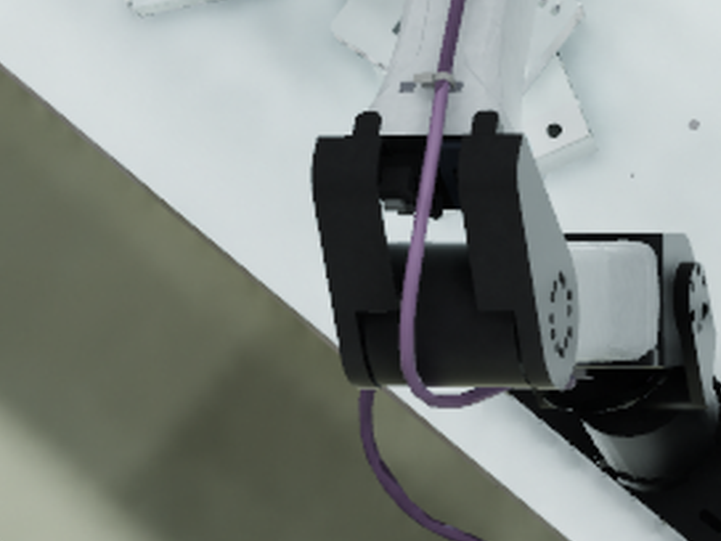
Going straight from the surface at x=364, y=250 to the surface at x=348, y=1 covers 0.5 metres.
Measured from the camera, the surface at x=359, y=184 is 2.6 metres away.
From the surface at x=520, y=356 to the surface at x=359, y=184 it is 0.1 metres.
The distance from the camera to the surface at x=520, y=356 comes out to 2.6 metres.
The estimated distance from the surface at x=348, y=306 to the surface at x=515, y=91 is 0.1 metres.
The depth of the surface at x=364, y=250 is 2.6 metres.
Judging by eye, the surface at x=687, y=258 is 2.9 metres from the camera.
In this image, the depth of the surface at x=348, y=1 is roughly 3.1 metres.
